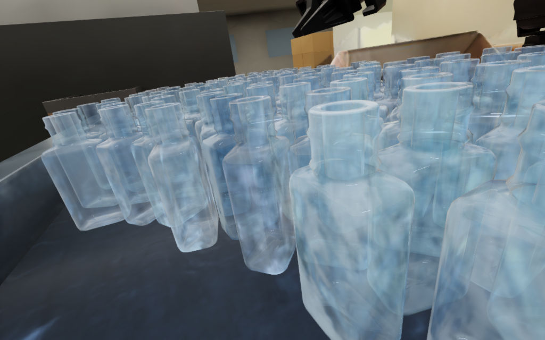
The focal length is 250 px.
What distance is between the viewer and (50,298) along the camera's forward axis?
128 mm

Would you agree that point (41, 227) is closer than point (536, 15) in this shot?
Yes

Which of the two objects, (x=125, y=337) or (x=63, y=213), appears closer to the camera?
(x=125, y=337)

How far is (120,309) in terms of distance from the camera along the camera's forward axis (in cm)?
11.6

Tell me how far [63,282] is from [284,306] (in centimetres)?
12.3

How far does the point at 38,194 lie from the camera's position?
0.200 m

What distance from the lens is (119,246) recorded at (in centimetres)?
16.1

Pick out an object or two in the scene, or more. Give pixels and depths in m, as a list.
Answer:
- clear bottle (267, 151): 0.103 m

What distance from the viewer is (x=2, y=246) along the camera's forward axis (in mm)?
154

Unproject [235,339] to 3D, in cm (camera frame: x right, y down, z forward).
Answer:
(-1.4, 6.5, 9.6)

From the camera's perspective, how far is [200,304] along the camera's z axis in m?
0.113

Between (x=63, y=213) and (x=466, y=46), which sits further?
(x=466, y=46)

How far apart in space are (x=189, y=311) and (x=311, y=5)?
1.547 feet

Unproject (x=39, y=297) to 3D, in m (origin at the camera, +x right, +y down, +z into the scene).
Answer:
(-0.119, 0.066, 0.130)

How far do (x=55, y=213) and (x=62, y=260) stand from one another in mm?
80

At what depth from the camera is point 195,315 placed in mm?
108

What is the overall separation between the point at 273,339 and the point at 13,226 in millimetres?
187

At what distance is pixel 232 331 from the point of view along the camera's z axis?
0.099 meters
